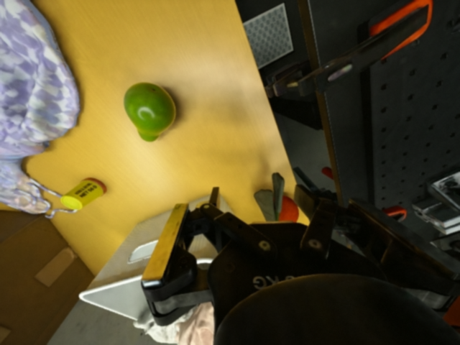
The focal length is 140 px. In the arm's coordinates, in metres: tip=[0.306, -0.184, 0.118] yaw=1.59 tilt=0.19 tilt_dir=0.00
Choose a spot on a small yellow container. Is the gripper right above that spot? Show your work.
Small yellow container: at (83, 192)
Where the gripper would land: (245, 151)
Gap right in the image ≈ -0.334 m
Gap up in the image ≈ -0.062 m
Image right, in the arm's axes = (cos(yaw), sin(yaw)) = (cos(1.59), sin(1.59)) = (-0.019, 1.000)
Image up, in the arm's axes = (-sin(yaw), cos(yaw)) = (-1.000, -0.019)
Move = gap right × image right + gap up × image up = -0.334 × (-0.019, 1.000) + (-0.062) × (-1.000, -0.019) = (0.068, -0.333) m
New position = tip + move = (0.306, -0.184) + (0.068, -0.333) = (0.374, -0.517) m
Distance to move = √(0.068² + (-0.333)²) = 0.340 m
Lined up (within 0.02 m)? 0.340 ≥ 0.02, so no
